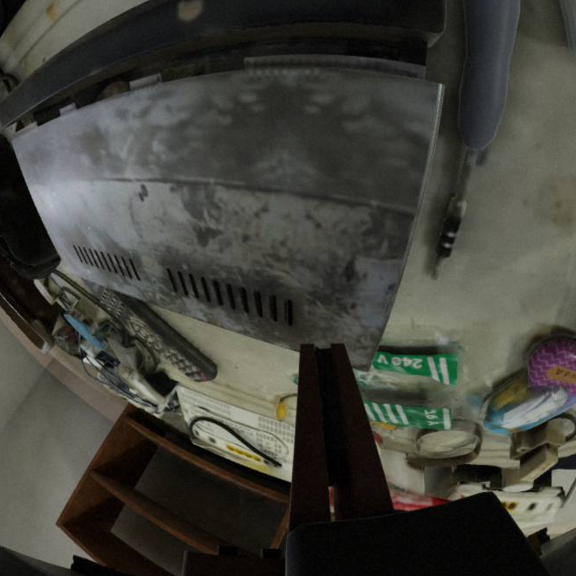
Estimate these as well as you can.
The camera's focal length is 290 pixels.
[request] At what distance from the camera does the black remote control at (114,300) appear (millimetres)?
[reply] 248 millimeters
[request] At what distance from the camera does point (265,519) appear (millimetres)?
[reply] 962 millimeters
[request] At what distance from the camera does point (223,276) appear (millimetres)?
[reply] 126 millimeters
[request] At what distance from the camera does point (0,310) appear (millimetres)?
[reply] 1102 millimeters
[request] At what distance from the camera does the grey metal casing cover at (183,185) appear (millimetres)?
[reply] 101 millimeters
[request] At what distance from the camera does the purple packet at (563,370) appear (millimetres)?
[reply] 112 millimeters
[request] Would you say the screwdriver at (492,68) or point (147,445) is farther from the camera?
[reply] point (147,445)
